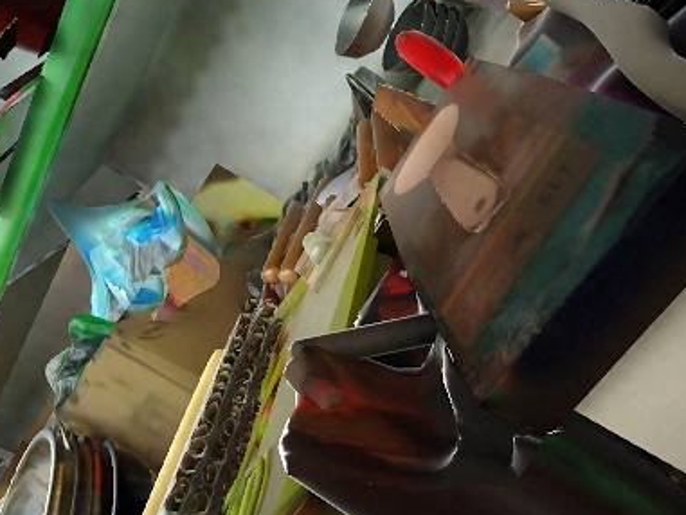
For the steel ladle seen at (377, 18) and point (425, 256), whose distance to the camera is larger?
The steel ladle seen at (377, 18) is the farther one.
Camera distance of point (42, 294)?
About 1277 mm.
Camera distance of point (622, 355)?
250 mm.
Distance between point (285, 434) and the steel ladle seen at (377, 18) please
roughly 461 mm
